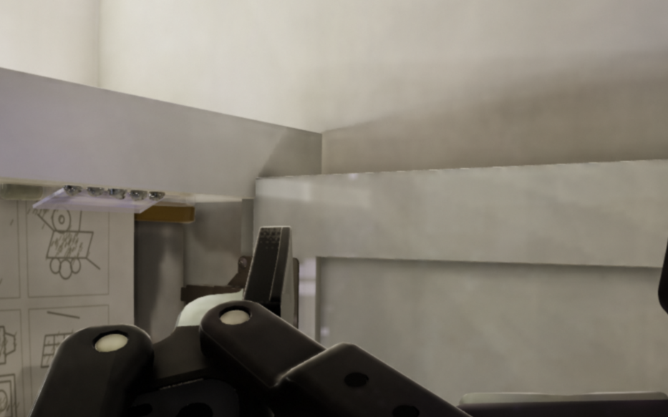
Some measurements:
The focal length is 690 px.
Q1. whats closer to the camera pixel x=444, y=159 or pixel x=273, y=277
A1. pixel x=273, y=277

Q2. How far would I have to move to get from pixel x=386, y=356 to pixel x=3, y=48 in a straight line?
A2. approx. 489 mm

Q3. Nearer to camera: pixel x=240, y=367, or pixel x=386, y=356?
A3. pixel x=240, y=367

Q4. how much further back is pixel x=3, y=48 compared to pixel x=444, y=43
A4. approx. 174 mm

Q5. Tell me how far into the scene pixel x=11, y=271 sits, measured from the camera.
A5. approx. 427 mm

Q6. Say how far pixel x=11, y=271 is from pixel x=240, y=367.
A6. approx. 375 mm

